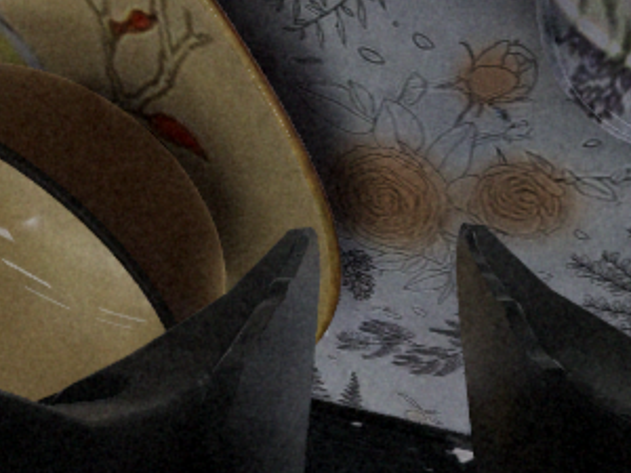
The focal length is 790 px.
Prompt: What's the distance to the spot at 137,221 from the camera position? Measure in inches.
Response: That's 7.2 in.

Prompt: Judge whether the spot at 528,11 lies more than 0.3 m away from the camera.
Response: nope

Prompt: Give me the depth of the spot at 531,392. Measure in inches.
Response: The camera is 3.3 in from the spot at 531,392.

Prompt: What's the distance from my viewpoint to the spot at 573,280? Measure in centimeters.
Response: Looks like 23.5 cm.

